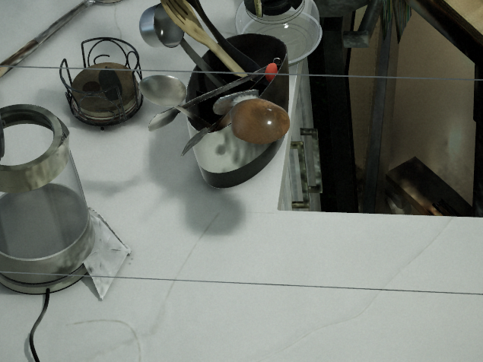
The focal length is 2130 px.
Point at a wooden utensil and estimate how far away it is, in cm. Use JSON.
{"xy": [179, 15], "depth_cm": 301.4}
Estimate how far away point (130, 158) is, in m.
3.154
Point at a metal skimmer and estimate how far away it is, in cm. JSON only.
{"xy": [12, 58], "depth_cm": 331.1}
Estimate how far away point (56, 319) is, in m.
2.958
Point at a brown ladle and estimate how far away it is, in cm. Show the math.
Pixel: (247, 116)
Edges: (247, 142), (262, 98)
Span in the image = √((262 - 247)² + (142 - 98)²) = 46 px
Actual span ≈ 6.6 cm
Depth = focal length × actual span / span in the image = 2130 × 6.6 / 46 = 305.6 cm
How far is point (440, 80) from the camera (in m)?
4.489
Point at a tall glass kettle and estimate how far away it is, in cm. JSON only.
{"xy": [20, 147], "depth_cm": 298.4}
